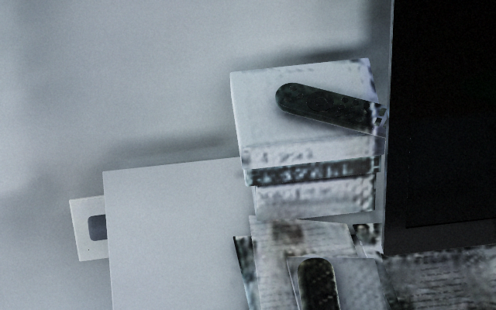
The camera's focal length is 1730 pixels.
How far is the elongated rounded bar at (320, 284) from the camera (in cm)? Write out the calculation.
True size ≈ 4.1 cm
Endpoints: (298, 287), (336, 282)
Size in the image = √((336 − 298)² + (287 − 282)²) = 38 px
Distance = focal length × true size ÷ size in the image = 1730 × 4.1 ÷ 38 = 186.7 cm
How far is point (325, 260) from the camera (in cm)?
186.8
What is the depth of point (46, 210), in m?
2.066
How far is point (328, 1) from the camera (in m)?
1.881
